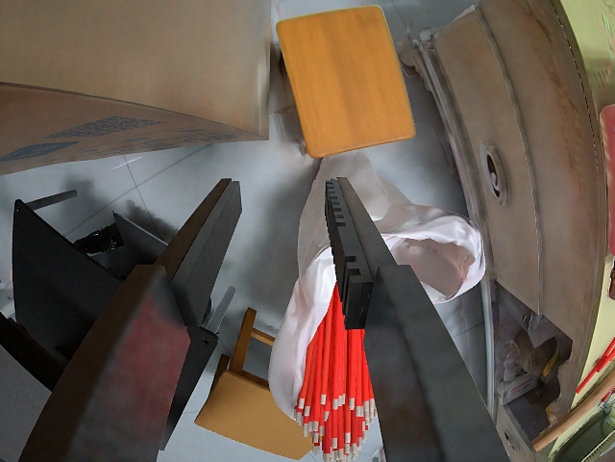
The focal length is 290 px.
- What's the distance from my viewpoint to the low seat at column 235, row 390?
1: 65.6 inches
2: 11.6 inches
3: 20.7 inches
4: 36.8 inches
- 3
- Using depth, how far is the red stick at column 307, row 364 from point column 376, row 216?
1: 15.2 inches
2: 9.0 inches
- 2
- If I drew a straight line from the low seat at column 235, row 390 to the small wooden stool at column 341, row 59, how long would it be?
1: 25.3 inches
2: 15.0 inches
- 1
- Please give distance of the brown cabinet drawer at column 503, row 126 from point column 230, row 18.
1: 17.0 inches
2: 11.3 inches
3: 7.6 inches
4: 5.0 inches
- 1
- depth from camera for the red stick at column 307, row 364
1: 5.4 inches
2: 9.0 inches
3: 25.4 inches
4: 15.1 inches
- 4
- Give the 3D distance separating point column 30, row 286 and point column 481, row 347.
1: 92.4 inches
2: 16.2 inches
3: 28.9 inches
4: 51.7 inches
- 4
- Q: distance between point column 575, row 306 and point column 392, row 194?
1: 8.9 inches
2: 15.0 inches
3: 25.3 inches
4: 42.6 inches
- 2
